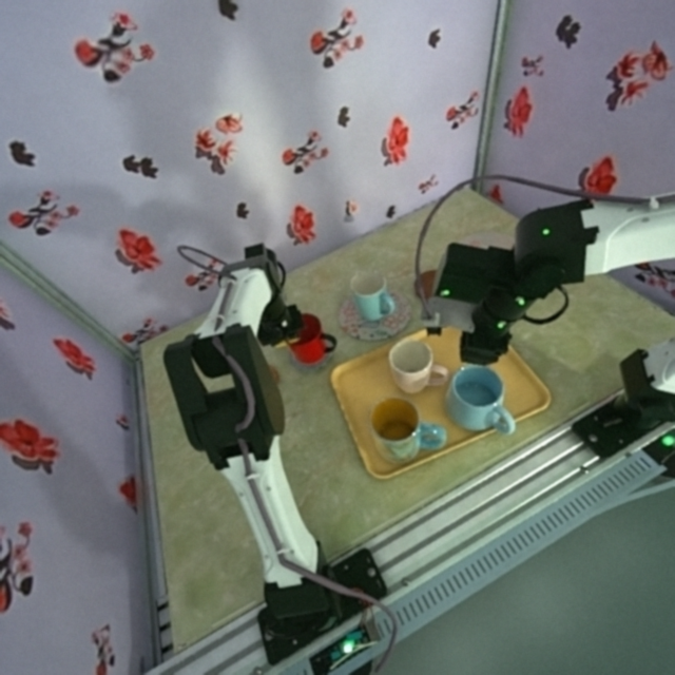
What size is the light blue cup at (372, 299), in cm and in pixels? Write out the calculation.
Physical size ≈ 12.1 cm
Endpoints: (362, 271), (379, 318)
Apparent size = √((379 - 362)² + (318 - 271)²) = 50 px
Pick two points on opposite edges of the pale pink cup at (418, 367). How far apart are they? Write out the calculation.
Physical size ≈ 9.9 cm
Endpoints: (409, 338), (425, 386)
Apparent size = √((425 - 409)² + (386 - 338)²) = 51 px
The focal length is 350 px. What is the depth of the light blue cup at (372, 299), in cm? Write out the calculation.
Depth = focal length · physical size / apparent size = 350 · 12.1 / 50 = 84.7 cm
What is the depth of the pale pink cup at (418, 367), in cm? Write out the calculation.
Depth = focal length · physical size / apparent size = 350 · 9.9 / 51 = 67.9 cm
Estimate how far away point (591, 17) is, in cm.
66.3
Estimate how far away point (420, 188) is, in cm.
106.1
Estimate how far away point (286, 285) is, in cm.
100.9
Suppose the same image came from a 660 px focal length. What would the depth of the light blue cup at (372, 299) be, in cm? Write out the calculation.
Depth = focal length · physical size / apparent size = 660 · 12.1 / 50 = 159.7 cm
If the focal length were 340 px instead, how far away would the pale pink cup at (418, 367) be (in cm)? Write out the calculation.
Depth = focal length · physical size / apparent size = 340 · 9.9 / 51 = 66.0 cm
